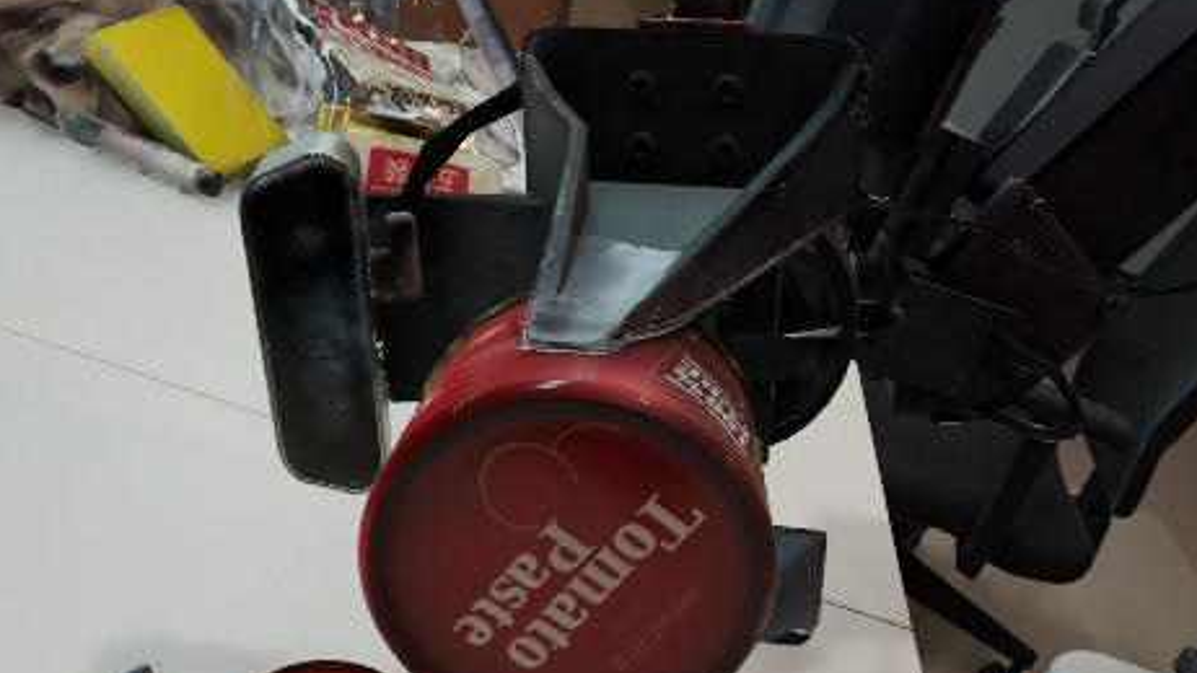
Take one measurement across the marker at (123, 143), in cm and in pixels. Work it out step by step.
True span ≈ 10.6 cm
Endpoints: (64, 117), (225, 188)
Apparent span = √((225 − 64)² + (188 − 117)²) = 176 px
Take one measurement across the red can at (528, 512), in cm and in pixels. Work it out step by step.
True span ≈ 4.9 cm
Endpoints: (373, 485), (779, 557)
Apparent span = √((779 − 373)² + (557 − 485)²) = 412 px
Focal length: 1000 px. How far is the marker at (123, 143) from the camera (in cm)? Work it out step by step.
Depth = focal length × true span ÷ apparent span = 1000 × 10.6 ÷ 176 = 60.2 cm
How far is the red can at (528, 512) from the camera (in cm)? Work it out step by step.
Depth = focal length × true span ÷ apparent span = 1000 × 4.9 ÷ 412 = 11.9 cm
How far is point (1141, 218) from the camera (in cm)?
30.4
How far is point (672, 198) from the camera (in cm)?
17.5
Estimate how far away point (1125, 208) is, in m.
0.301
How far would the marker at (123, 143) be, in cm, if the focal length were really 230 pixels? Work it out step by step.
Depth = focal length × true span ÷ apparent span = 230 × 10.6 ÷ 176 = 13.9 cm
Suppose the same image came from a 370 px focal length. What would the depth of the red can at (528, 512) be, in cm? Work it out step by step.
Depth = focal length × true span ÷ apparent span = 370 × 4.9 ÷ 412 = 4.4 cm
